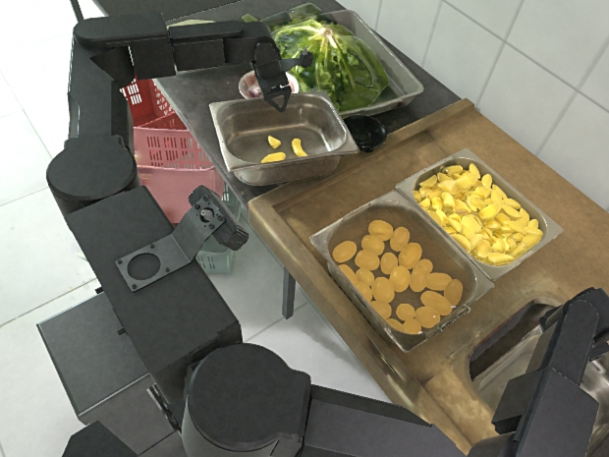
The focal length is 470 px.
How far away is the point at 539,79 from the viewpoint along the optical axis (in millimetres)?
1263

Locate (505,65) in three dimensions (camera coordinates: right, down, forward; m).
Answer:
(0.581, -0.471, 1.333)

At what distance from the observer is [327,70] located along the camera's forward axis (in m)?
1.381

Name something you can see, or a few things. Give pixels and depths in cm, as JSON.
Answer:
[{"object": "steel container", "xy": [399, 301], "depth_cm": 98.5}, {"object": "steel pan", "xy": [246, 129], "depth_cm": 132.6}]

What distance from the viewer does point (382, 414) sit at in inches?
21.73

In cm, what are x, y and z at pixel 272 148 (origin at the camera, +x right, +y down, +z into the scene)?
(-8.6, -21.9, 130.3)

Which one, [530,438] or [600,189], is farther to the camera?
[600,189]

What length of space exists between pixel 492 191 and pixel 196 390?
938 mm

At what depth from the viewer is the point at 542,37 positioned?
1205 millimetres

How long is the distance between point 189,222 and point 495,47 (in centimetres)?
113.0

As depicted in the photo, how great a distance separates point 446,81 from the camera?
1545mm

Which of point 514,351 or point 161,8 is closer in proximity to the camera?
point 514,351

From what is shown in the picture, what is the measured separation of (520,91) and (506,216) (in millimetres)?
433

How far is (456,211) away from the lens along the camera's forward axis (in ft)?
3.697

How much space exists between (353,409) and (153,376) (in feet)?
0.750

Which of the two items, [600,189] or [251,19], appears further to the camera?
[251,19]

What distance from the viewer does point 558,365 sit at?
636 mm

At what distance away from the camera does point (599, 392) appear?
1083 mm
